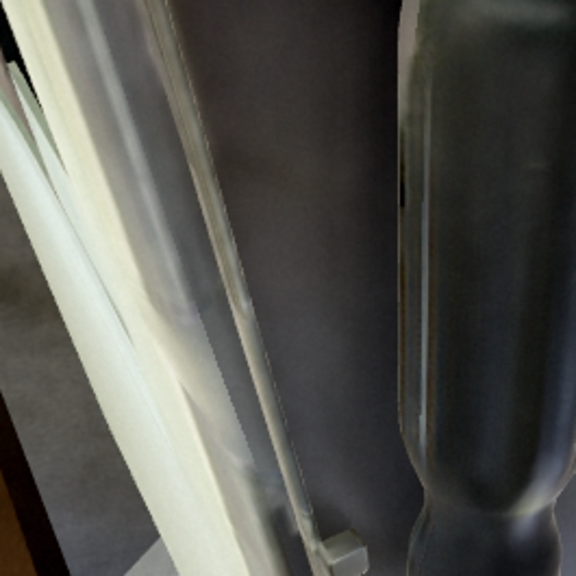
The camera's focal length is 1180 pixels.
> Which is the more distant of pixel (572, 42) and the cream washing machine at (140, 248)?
cream washing machine at (140, 248)
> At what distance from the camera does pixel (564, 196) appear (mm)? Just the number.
120
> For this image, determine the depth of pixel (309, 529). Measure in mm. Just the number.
165
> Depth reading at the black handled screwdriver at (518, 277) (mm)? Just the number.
126
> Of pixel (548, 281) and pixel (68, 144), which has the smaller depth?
pixel (548, 281)
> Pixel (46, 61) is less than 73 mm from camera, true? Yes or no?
no
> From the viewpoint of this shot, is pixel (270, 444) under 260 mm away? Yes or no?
yes
